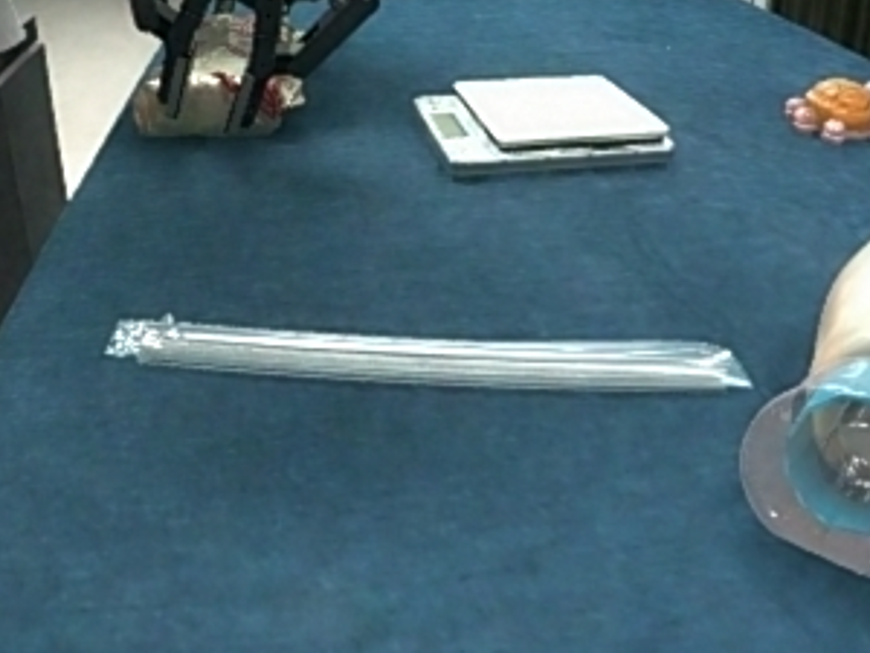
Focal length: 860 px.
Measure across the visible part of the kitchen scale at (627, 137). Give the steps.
Physical span: about 12.6 cm
Edges: (423, 132), (654, 116)
Span in pixels = sqrt((654 - 423)^2 + (132 - 116)^2) = 232 px
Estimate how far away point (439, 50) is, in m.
0.641
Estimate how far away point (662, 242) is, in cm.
34.7
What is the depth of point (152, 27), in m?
0.405
